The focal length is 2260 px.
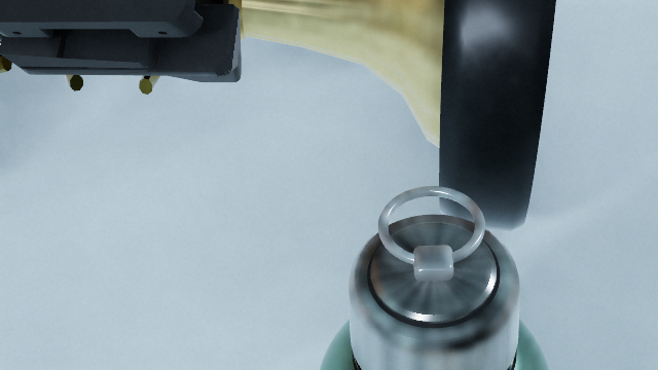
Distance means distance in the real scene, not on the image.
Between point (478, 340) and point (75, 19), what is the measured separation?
0.147 metres

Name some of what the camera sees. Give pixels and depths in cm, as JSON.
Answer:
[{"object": "bottle cap", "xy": [415, 317], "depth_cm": 56.6}]

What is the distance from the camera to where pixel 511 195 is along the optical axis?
2.250 feet

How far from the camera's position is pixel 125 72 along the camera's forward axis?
0.645 meters

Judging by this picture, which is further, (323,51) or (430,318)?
(323,51)

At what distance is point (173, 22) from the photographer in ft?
2.005

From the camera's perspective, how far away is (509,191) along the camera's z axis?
2.245ft

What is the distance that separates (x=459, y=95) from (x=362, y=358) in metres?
0.111

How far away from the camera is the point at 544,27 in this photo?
65.8 centimetres

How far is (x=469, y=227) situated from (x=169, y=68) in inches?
4.21

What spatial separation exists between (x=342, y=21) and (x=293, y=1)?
0.018 metres

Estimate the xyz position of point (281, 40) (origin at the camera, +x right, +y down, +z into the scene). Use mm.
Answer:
(-16, -47, 734)

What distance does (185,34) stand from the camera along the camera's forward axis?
62.0 centimetres

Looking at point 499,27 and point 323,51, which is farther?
point 323,51

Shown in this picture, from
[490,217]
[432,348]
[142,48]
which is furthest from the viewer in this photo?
[490,217]

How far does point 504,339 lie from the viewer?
0.576 meters

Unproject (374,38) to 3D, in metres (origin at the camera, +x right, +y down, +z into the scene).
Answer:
(0.014, -0.046, 0.713)

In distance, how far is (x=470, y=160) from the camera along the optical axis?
2.219ft
